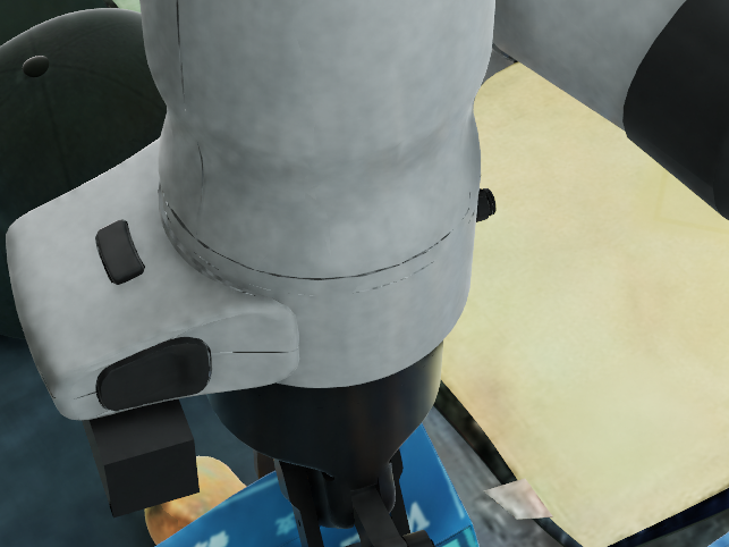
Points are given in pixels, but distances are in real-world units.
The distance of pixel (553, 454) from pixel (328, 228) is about 31.1 centimetres.
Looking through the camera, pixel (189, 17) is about 37.1 centimetres away.
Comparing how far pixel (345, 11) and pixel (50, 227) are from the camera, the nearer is pixel (345, 11).
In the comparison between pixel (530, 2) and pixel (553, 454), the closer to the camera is pixel (530, 2).
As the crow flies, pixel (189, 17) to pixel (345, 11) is 3.8 centimetres.
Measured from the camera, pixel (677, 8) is 38.1 centimetres away.
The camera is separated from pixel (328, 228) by 41.0 centimetres.
